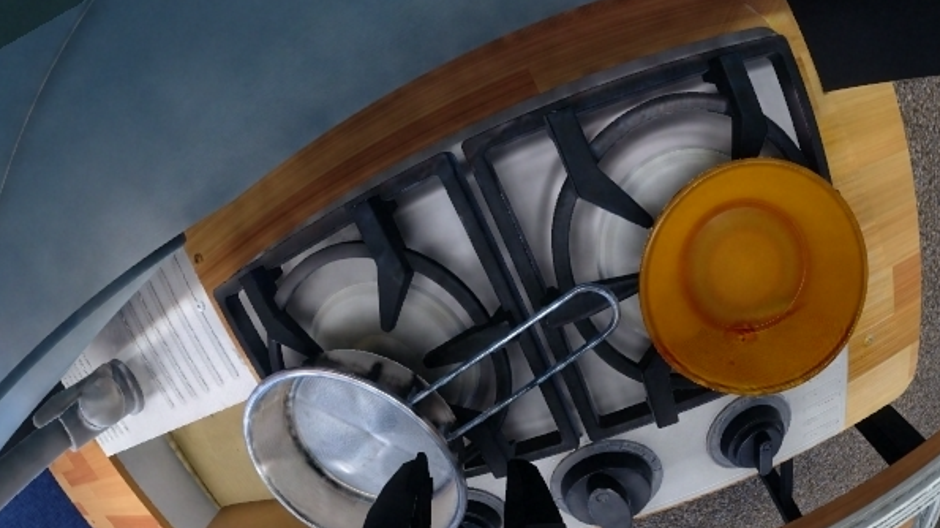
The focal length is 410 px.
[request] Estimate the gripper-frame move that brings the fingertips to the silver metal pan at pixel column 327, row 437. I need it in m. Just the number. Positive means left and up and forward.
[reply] (+0.068, -0.012, +0.034)
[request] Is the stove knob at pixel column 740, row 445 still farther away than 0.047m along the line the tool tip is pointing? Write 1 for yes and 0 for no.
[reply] 0
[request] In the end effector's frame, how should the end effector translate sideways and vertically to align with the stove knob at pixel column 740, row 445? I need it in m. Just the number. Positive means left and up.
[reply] (-0.125, -0.012)
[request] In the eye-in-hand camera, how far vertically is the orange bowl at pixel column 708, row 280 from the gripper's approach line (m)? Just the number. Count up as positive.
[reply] +0.067
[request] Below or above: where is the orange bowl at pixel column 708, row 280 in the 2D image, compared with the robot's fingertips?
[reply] above
